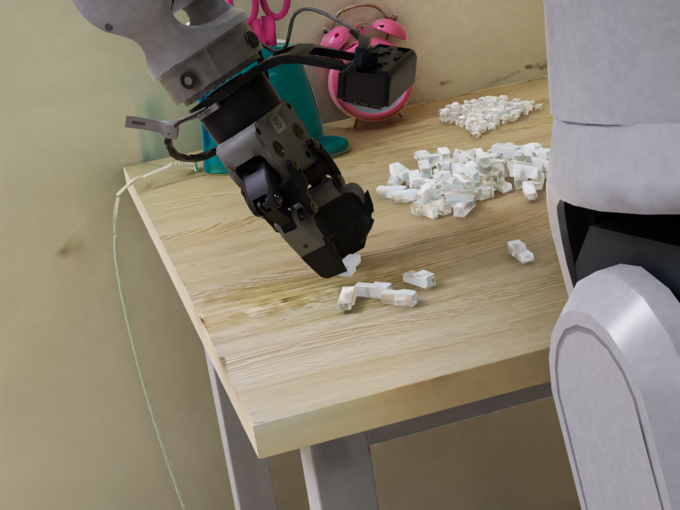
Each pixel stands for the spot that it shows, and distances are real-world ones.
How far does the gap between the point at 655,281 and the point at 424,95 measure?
2.738 ft

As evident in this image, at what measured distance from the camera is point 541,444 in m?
1.637

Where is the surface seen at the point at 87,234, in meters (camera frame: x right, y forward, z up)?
(-0.254, 1.407, 0.020)

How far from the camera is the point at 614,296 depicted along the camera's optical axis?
0.649 metres

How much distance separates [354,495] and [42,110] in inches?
23.66

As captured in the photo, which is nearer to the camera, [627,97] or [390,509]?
[627,97]

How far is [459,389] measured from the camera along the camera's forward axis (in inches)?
34.55

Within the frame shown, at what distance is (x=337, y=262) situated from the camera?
3.299ft

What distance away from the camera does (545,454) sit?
5.390ft

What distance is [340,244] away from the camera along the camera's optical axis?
1.042 m

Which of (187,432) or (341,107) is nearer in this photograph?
(341,107)

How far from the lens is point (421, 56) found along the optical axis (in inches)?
56.88

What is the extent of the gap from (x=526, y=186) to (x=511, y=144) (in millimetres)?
119

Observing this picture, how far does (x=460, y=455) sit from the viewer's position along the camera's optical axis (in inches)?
63.44

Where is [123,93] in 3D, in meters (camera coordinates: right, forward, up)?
(-0.212, 1.373, 0.158)

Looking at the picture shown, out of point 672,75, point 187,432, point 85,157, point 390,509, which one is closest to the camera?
point 672,75

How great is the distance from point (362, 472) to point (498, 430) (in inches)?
28.08

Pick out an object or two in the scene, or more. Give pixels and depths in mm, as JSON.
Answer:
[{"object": "white power cord", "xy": [114, 213], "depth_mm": 1316}, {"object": "connector housing", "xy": [455, 194], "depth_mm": 1128}, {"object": "white plastic connector", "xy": [422, 277], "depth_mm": 999}]
